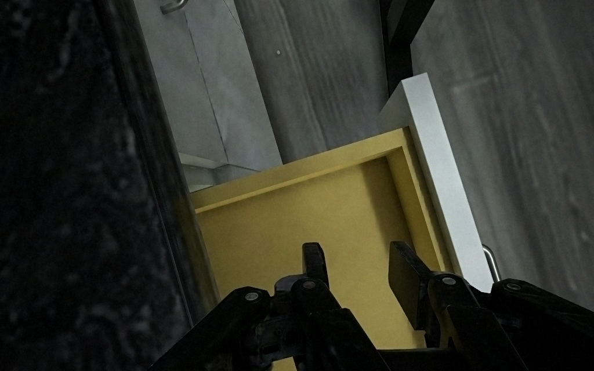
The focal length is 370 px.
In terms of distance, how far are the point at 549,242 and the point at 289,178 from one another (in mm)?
1033

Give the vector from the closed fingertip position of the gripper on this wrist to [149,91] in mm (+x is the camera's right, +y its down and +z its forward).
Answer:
(-122, -96, 75)

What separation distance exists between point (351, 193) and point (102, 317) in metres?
0.232

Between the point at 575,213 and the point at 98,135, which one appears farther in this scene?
the point at 575,213

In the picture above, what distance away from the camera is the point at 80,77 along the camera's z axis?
225 millimetres

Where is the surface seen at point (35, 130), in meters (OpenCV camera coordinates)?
(-0.160, -0.034, 0.228)

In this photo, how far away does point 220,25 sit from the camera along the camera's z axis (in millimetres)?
659

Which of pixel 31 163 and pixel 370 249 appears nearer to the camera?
pixel 31 163

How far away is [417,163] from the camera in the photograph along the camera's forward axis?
27.9cm

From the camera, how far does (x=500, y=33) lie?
3.420 feet

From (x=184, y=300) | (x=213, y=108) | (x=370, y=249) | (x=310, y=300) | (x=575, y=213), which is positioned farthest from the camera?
(x=575, y=213)

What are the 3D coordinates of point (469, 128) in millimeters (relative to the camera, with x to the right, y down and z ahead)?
(486, -161, 1048)

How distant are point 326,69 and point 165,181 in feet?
3.075

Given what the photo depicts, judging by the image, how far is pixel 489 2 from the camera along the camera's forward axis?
3.431ft

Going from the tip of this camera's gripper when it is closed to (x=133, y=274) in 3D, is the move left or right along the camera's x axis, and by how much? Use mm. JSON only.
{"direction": "left", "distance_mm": 123}

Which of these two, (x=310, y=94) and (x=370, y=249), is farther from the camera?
(x=310, y=94)

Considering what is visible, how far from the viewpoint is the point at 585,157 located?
1019 mm

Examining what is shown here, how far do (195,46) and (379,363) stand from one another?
435mm

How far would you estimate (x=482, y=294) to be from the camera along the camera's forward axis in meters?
0.126

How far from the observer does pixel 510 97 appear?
1039 millimetres

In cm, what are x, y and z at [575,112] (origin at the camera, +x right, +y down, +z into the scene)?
(76.5, -20.2, 102.3)

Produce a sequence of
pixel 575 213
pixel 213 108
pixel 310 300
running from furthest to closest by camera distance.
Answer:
pixel 575 213
pixel 213 108
pixel 310 300

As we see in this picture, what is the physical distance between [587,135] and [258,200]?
1.068 m

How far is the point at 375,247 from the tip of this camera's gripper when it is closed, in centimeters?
20.1

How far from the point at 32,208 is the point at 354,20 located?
3.408ft

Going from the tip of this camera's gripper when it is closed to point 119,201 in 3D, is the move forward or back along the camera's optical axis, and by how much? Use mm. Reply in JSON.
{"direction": "forward", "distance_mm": 53}

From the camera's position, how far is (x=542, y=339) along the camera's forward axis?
11.5 cm
